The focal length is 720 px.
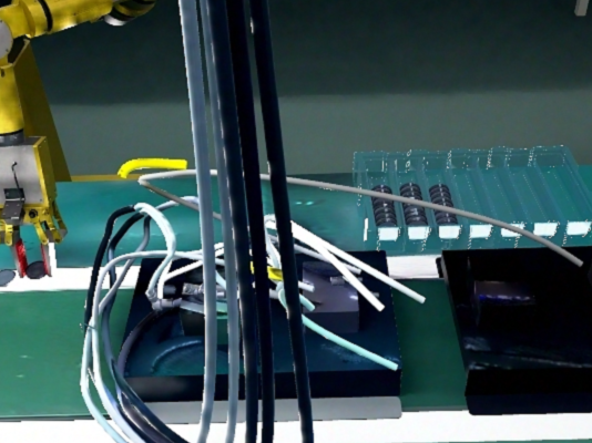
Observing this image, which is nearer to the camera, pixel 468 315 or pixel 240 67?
pixel 240 67

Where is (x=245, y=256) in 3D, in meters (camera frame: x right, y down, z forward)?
(-0.032, 0.022, 0.462)

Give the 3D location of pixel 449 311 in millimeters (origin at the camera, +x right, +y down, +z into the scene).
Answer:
(221, 130, 1039)

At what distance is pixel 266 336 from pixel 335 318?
0.420 metres

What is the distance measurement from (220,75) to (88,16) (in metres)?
0.768

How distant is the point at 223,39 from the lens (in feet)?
1.205

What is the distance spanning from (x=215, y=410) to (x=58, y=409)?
0.679ft

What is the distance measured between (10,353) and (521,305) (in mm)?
697

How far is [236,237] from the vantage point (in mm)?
452

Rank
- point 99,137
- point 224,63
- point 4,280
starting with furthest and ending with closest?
1. point 99,137
2. point 4,280
3. point 224,63

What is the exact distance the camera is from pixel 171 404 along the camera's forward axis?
931 mm

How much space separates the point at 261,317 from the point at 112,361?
17.61 inches

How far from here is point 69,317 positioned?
3.479 ft

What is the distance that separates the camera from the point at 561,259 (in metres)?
1.031

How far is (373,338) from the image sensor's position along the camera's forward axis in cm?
93.3

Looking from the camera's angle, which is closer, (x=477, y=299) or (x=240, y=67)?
(x=240, y=67)

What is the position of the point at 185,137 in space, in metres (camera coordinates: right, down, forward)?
(-0.423, -0.321, 2.751)

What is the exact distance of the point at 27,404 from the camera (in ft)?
3.106

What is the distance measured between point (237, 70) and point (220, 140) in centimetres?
5.0

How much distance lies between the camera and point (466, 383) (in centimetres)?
94.3

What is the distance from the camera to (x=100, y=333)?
3.392 feet

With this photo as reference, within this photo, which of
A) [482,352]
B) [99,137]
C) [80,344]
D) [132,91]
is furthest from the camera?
[132,91]

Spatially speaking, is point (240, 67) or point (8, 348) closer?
point (240, 67)
